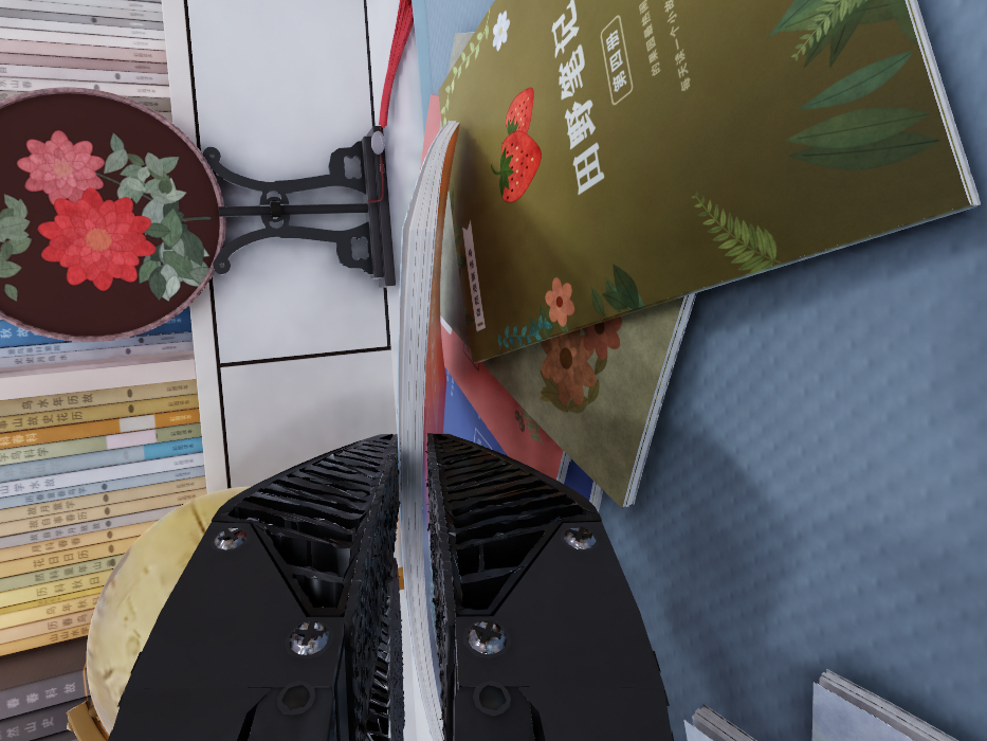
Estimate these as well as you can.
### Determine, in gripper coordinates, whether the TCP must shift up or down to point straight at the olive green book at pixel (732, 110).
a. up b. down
a

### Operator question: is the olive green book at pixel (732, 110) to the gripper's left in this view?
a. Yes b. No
b

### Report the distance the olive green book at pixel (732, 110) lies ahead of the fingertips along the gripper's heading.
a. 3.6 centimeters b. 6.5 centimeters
a

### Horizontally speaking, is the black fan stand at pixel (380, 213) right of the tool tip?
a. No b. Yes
a

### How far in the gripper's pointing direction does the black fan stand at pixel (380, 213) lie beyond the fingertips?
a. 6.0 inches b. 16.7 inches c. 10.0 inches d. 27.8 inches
b

